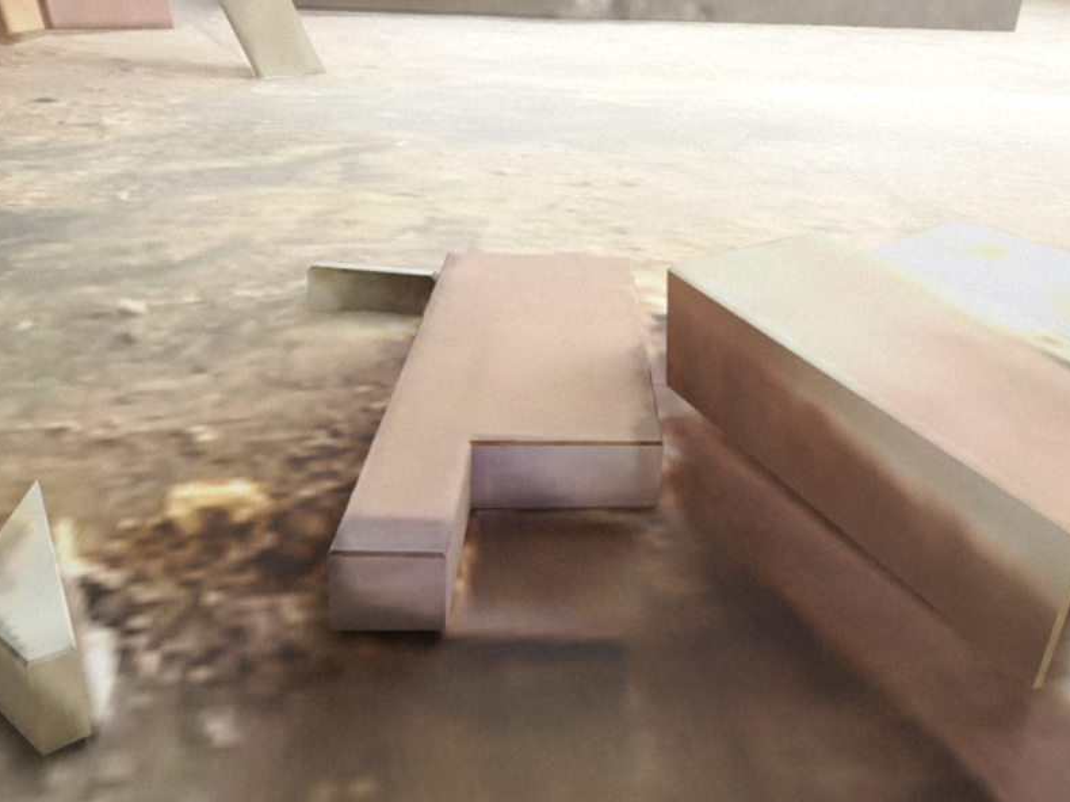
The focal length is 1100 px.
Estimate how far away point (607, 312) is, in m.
0.454
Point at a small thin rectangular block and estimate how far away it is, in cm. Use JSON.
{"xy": [412, 294], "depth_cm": 50.1}
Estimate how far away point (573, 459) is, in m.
0.354
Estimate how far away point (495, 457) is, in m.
0.351
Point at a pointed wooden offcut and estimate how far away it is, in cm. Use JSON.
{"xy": [26, 607], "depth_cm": 26.5}
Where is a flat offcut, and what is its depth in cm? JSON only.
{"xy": [515, 378], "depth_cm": 39.2}
